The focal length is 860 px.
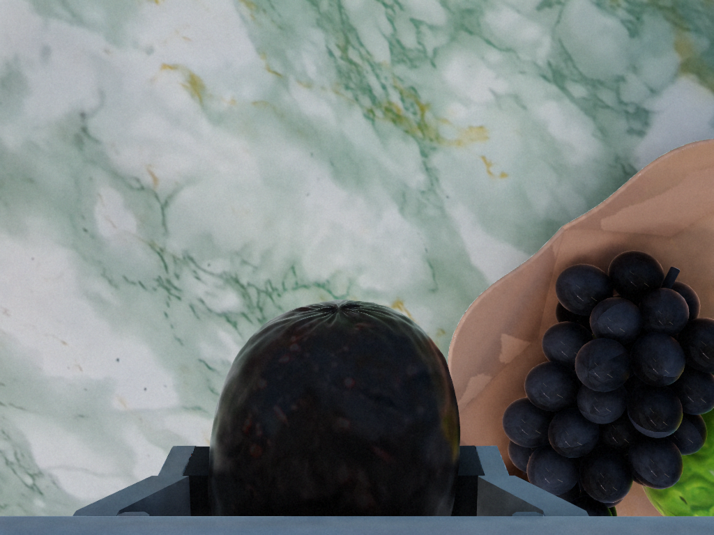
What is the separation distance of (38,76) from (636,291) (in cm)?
25.1

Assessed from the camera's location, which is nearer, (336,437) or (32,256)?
(336,437)

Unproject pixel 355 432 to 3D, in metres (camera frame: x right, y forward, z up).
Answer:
(0.000, 0.149, -0.029)

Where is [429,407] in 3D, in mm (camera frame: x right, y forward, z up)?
(13, 157, -26)

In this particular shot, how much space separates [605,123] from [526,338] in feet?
0.315

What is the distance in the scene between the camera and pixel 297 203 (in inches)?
14.28

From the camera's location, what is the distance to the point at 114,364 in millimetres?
379

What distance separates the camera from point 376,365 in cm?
15.4

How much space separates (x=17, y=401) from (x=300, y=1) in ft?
0.701

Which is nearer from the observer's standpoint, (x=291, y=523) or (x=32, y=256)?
(x=291, y=523)

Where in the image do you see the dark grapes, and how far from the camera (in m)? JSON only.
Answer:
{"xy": [616, 398], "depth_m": 0.304}

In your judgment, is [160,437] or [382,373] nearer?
[382,373]

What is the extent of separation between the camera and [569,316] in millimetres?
330

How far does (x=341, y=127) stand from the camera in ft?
1.167

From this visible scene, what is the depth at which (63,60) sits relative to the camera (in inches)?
13.78

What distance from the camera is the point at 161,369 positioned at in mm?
379

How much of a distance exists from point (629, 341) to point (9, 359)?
261 millimetres

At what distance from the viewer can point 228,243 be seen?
1.203 ft
